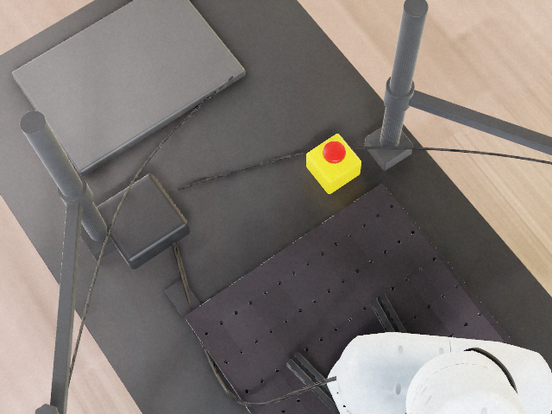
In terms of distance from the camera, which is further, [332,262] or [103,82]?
[103,82]

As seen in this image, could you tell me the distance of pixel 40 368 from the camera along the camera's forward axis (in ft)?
7.657

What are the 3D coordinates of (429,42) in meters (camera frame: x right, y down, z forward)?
(0.424, -0.452, 2.628)

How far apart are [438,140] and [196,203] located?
3.447 ft

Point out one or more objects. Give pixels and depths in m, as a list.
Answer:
- laptop [118,61]: 1.742 m

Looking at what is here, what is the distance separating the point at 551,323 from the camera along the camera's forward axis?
1.558 m

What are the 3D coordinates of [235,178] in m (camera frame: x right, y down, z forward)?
(-0.070, -0.051, 1.671)

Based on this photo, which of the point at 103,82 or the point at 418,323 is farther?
the point at 103,82

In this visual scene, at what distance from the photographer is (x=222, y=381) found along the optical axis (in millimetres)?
1519

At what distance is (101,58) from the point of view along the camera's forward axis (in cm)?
174.5

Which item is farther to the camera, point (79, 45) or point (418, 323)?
point (79, 45)

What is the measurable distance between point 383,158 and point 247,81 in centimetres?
29.6

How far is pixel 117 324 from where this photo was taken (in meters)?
1.577

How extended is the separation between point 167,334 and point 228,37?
0.573 metres

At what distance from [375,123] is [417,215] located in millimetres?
187

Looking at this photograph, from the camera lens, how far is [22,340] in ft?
7.744

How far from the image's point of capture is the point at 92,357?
2.340 meters

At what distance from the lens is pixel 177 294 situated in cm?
158.7
